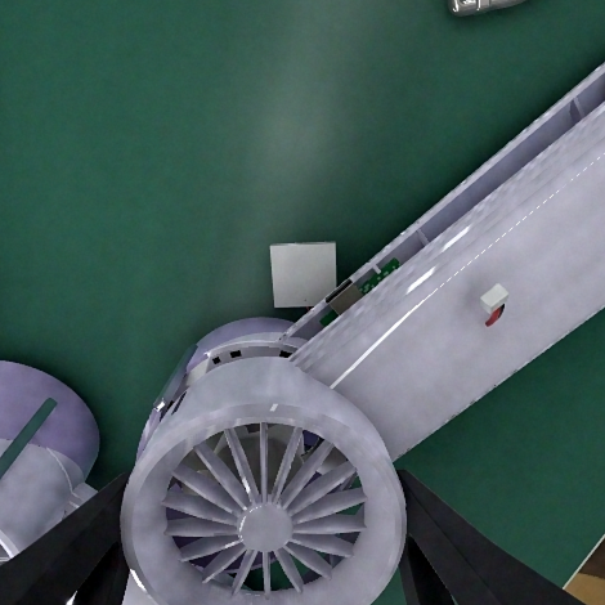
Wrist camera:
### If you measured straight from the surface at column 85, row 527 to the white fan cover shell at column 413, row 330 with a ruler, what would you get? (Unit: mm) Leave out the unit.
77

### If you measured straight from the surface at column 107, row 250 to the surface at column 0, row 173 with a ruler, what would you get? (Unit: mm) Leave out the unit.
38

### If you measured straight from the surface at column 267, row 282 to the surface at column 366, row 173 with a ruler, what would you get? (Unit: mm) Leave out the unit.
46

